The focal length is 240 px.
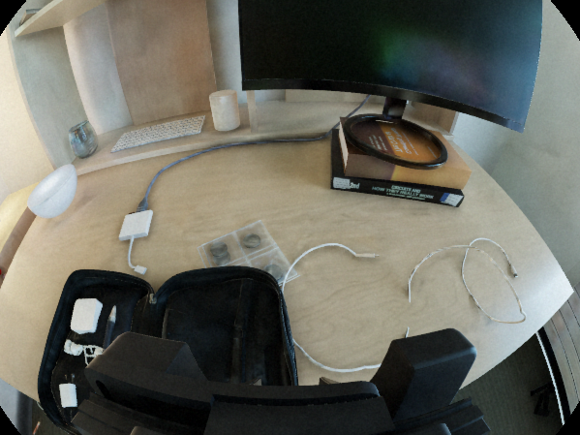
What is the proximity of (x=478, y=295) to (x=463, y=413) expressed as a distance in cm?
33.1

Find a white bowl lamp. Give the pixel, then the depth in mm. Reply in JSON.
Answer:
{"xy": [55, 196], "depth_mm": 311}

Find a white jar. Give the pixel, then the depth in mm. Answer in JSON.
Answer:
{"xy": [220, 102], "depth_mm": 478}

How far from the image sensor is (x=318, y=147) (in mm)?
504

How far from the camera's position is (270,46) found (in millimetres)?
286

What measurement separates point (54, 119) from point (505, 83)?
1.090 metres

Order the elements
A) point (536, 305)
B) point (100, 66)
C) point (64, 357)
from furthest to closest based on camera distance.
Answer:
1. point (100, 66)
2. point (536, 305)
3. point (64, 357)

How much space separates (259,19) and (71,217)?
0.531m

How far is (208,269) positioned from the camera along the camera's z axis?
246mm

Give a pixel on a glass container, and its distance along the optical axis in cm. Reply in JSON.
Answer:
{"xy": [79, 147], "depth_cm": 45.6}

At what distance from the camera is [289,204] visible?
0.374m

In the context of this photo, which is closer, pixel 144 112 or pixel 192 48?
pixel 192 48

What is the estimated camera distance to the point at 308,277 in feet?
0.927

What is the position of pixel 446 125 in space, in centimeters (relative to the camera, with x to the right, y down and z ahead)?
(48.6, -28.7, 58.2)

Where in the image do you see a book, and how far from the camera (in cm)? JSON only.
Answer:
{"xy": [388, 190], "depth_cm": 37.7}

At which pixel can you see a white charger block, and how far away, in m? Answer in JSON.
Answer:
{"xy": [82, 307], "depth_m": 0.200}

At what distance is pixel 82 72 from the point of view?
478 millimetres

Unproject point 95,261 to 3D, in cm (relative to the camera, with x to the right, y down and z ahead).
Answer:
(-31.8, 7.0, 28.9)

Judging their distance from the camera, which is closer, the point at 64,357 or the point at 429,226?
the point at 64,357

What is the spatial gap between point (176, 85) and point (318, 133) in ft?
1.498

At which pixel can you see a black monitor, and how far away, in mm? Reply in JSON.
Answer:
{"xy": [442, 32], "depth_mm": 231}

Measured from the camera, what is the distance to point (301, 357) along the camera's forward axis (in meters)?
0.214

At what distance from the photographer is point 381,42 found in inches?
10.39
